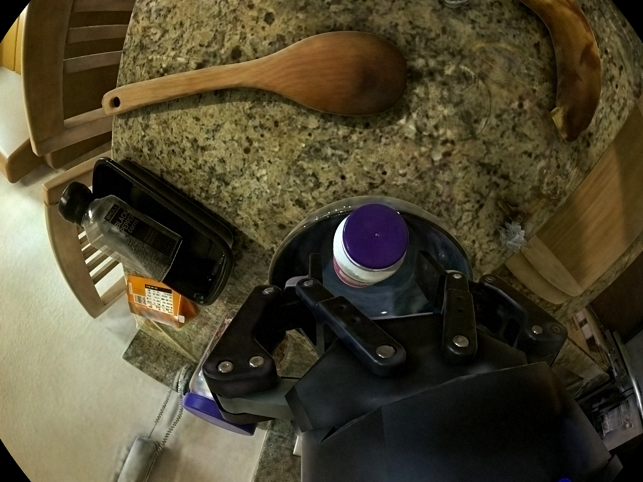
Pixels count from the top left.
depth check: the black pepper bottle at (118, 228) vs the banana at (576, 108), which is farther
black pepper bottle
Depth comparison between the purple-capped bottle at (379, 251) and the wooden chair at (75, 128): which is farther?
wooden chair
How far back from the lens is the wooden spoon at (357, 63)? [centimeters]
14.4
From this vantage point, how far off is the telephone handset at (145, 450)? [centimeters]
36.8
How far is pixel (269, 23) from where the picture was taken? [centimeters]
15.3
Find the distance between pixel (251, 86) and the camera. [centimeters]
17.0
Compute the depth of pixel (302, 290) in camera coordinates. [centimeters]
11.4
